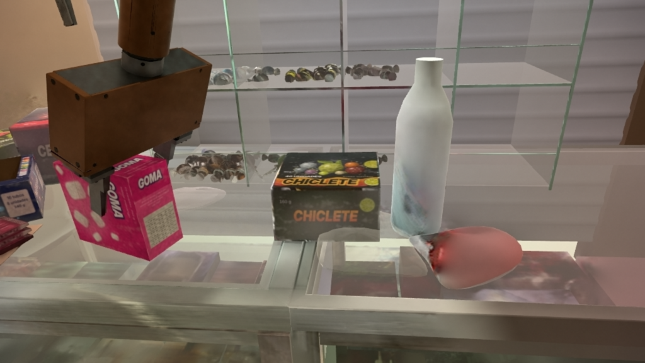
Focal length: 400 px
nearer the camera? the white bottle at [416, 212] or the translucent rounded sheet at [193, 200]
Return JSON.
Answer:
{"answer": "white bottle"}
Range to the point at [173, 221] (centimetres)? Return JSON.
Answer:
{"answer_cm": 48.5}
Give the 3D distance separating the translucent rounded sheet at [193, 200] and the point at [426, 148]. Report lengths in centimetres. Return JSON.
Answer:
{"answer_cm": 33.9}
